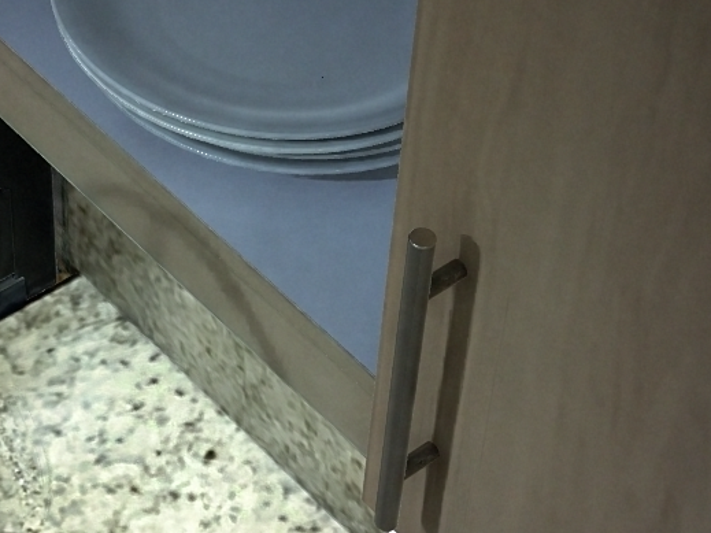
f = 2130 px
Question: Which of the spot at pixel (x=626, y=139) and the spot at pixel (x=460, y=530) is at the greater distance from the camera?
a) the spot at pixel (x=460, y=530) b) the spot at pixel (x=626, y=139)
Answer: a

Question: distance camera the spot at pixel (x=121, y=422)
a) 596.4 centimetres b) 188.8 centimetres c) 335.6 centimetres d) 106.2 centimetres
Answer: b

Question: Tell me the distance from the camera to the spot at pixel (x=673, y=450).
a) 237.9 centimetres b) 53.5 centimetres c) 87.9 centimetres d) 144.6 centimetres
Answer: c

